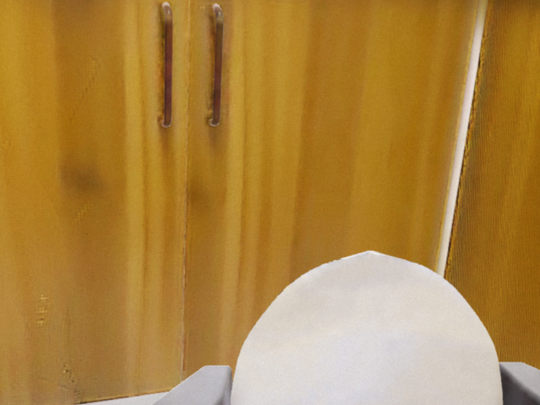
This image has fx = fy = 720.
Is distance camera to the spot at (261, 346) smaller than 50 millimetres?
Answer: No
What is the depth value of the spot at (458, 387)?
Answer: Approximately 103 millimetres
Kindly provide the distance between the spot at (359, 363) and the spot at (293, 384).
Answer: Approximately 10 millimetres
